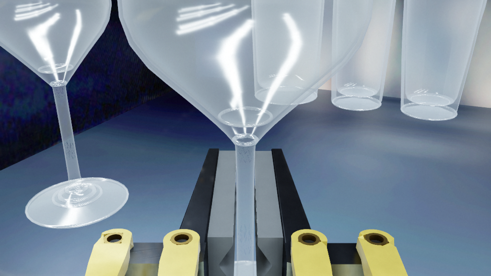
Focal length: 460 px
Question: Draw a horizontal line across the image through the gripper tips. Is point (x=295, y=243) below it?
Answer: yes

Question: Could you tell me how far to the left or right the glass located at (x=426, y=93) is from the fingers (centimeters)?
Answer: right: 17.8 cm

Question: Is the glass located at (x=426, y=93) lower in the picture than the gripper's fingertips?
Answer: no

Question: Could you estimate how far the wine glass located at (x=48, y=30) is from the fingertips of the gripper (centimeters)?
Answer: 13.6 cm

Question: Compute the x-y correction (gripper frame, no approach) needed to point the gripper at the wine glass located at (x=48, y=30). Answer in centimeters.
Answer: left: 10.5 cm, up: 5.2 cm

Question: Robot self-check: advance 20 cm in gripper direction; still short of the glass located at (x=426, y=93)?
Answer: yes

